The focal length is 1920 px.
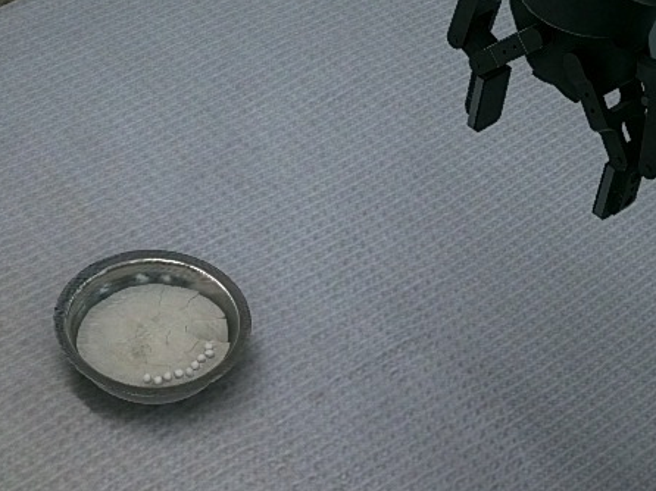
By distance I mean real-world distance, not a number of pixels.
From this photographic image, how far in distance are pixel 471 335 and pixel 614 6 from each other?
18.35 inches

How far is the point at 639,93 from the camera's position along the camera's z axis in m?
1.007

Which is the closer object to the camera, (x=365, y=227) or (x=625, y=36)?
(x=625, y=36)

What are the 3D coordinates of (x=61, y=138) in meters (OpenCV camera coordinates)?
(-0.206, -0.082, 1.481)

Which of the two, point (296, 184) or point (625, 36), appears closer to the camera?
point (625, 36)

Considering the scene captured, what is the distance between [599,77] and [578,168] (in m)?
0.543

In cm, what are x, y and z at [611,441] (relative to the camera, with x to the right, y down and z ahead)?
(19.3, 13.4, 131.4)

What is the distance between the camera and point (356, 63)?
5.235ft

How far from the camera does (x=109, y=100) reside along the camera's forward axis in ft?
4.994

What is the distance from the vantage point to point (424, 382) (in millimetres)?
1334

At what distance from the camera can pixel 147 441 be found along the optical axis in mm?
1264

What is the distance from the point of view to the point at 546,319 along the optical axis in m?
1.395

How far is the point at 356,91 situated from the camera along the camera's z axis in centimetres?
156.8

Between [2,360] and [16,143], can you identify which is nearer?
[2,360]

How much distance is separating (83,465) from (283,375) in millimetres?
160

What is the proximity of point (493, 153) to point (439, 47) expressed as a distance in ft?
0.459

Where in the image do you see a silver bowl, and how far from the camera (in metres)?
(130, 268), 1.335 metres

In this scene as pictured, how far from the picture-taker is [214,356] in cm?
129.1
